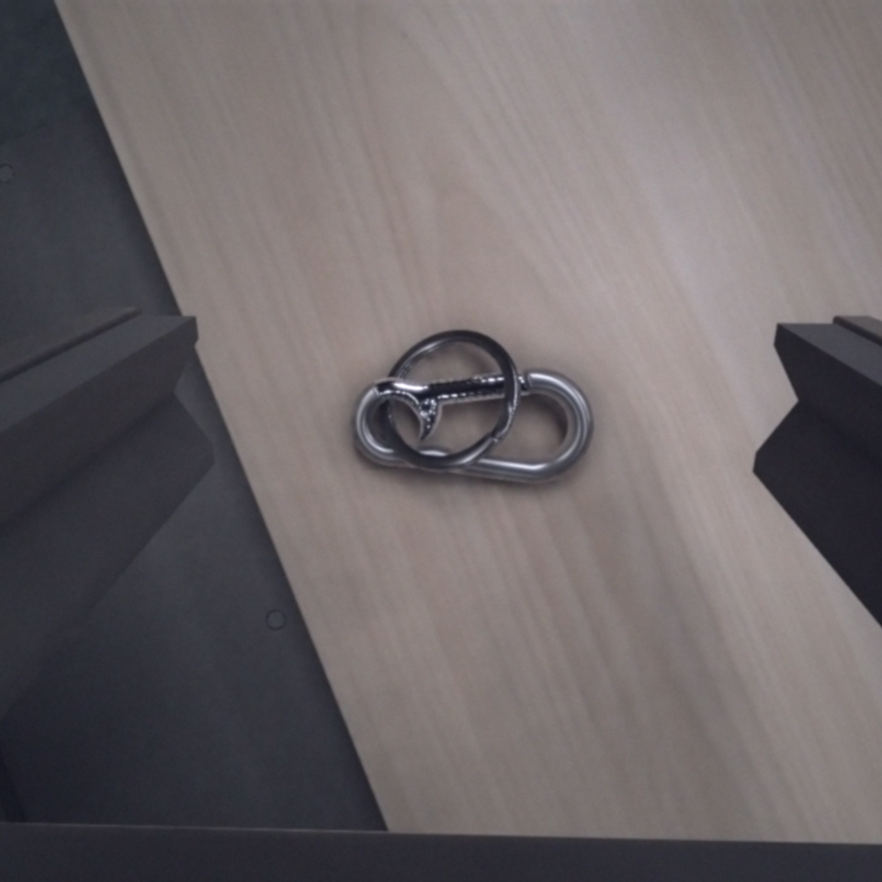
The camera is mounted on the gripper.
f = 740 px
Width of the silver snap hook near (555, 463) please. Reply in plain English.
In reality, the silver snap hook near (555, 463) is 2.8 centimetres wide.

what length is the silver snap hook near (555, 463)
Reply in plain English.
The estimated length of the silver snap hook near (555, 463) is 4.6 centimetres.

